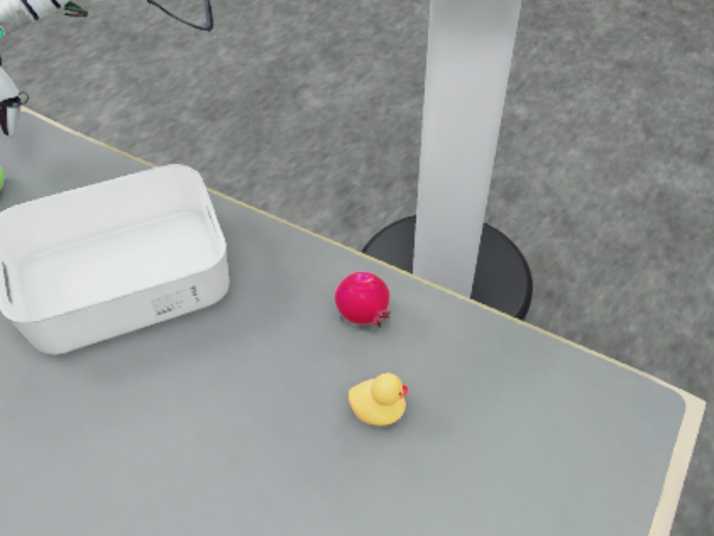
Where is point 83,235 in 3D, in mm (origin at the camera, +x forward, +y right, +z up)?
(1133, -403, 46)

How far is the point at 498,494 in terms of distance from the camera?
864 mm

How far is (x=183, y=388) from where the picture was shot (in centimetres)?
97.3

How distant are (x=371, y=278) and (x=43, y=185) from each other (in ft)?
1.903

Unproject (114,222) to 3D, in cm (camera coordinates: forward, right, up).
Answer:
(113.9, -36.0, 6.6)

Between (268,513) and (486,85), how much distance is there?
789 millimetres

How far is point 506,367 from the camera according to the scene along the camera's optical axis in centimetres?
98.2

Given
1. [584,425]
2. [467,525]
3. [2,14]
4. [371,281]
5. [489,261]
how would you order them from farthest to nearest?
[489,261] → [2,14] → [371,281] → [584,425] → [467,525]

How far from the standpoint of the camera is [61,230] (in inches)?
43.86

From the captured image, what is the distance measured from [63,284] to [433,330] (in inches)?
20.97

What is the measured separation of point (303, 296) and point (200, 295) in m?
0.144

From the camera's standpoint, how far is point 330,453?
905 mm

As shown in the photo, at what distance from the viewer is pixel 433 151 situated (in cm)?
138.8

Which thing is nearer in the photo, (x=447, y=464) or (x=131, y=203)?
(x=447, y=464)

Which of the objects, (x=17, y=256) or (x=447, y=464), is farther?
(x=17, y=256)

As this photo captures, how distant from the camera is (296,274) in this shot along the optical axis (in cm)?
109.5

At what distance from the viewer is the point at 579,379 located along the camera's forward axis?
0.967m
